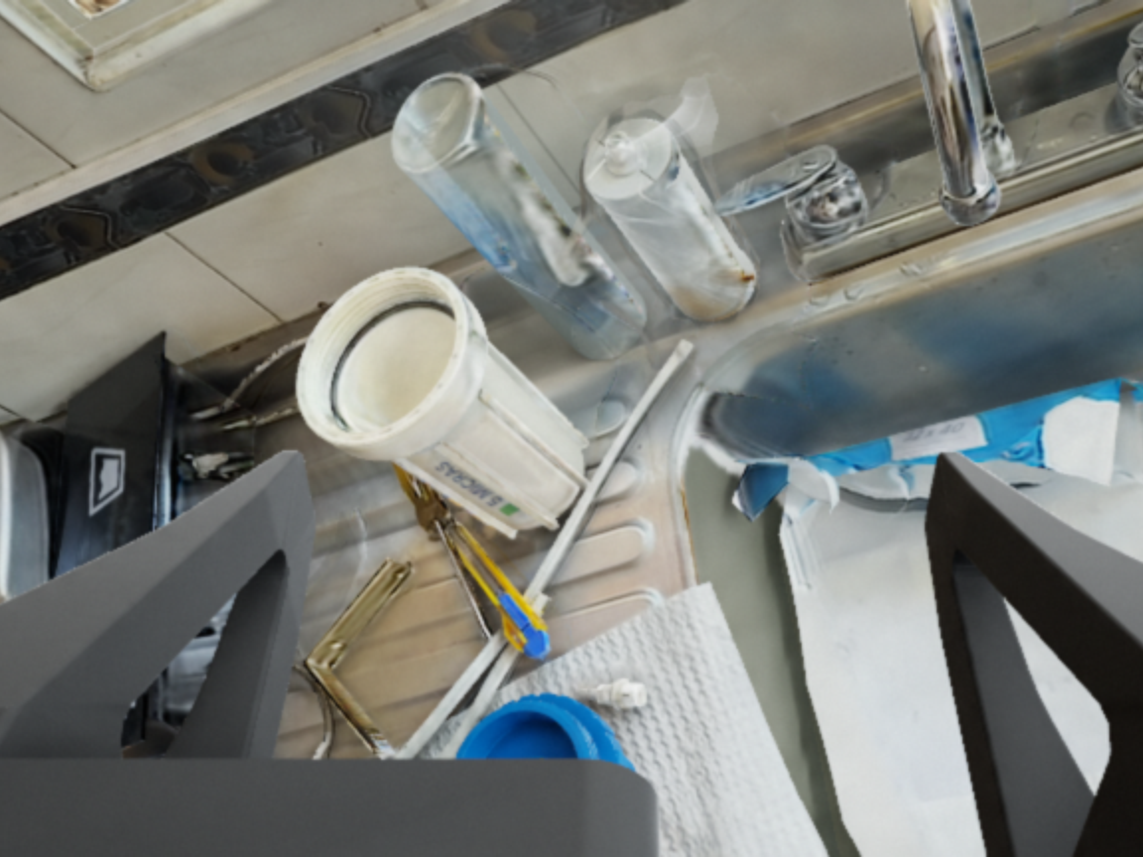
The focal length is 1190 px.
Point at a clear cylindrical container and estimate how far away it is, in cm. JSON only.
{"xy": [510, 207], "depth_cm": 68.3}
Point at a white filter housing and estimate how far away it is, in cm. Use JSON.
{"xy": [407, 348], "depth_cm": 72.8}
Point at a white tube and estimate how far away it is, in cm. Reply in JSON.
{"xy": [624, 435], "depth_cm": 78.7}
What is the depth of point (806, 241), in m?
0.77
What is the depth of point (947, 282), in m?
0.76
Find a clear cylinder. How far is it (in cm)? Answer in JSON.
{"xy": [635, 191], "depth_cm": 66.9}
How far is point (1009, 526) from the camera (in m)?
0.14
